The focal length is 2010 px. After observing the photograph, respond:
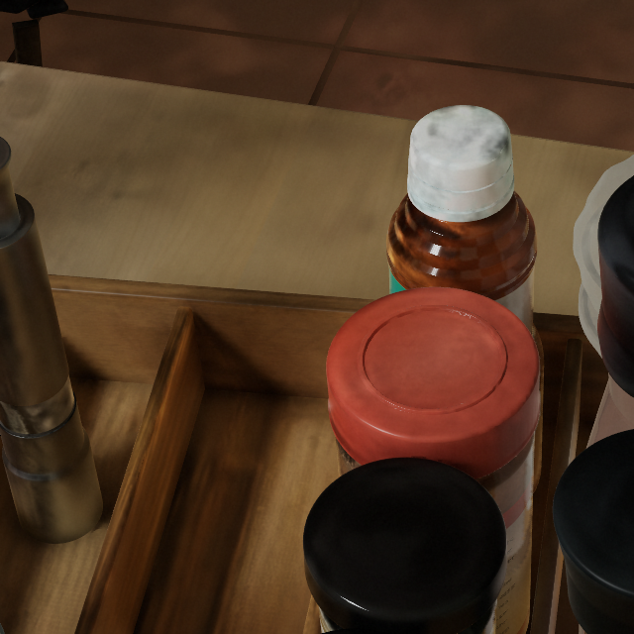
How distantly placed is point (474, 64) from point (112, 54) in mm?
417

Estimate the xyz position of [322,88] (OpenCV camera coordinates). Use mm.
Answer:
(6, -256, 2249)

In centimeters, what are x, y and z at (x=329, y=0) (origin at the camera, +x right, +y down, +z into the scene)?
(1.5, -37.3, 236.3)

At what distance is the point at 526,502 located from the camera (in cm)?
55.1

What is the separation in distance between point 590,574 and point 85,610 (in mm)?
175

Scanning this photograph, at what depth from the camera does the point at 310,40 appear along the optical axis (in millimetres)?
2313

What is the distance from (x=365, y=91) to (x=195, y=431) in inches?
63.02

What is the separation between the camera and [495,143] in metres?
0.541

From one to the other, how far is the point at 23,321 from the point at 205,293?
96mm

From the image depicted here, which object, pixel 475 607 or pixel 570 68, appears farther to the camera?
pixel 570 68

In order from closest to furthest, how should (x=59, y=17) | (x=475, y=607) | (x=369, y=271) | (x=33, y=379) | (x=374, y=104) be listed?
1. (x=475, y=607)
2. (x=33, y=379)
3. (x=369, y=271)
4. (x=374, y=104)
5. (x=59, y=17)

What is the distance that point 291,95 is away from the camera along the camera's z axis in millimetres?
2245

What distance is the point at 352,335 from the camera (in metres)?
0.535

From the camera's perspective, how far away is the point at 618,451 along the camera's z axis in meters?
0.480

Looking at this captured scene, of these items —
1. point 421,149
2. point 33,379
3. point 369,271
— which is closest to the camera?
point 421,149

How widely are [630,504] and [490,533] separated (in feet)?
0.132

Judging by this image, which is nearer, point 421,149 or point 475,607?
point 475,607

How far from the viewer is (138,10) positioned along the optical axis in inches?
93.45

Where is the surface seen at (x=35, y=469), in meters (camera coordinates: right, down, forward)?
(-0.087, 0.047, 0.616)

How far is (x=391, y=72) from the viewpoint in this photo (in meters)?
2.262

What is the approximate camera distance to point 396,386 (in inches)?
20.52

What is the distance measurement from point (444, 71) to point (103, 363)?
161.5 centimetres

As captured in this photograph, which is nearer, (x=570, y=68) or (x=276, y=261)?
(x=276, y=261)
